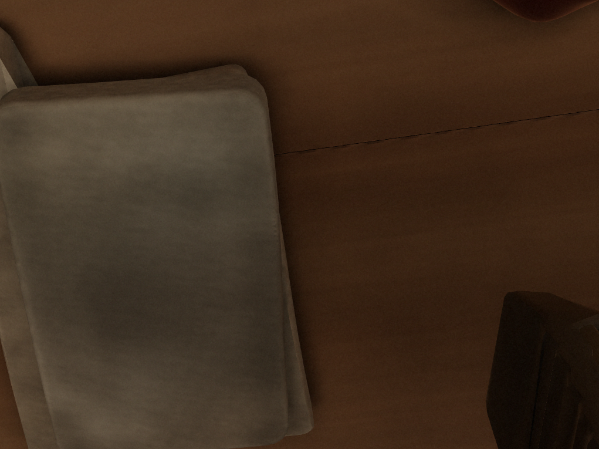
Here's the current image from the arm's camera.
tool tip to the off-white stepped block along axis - 31 mm
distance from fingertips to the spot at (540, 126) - 90 mm
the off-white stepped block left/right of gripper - Left
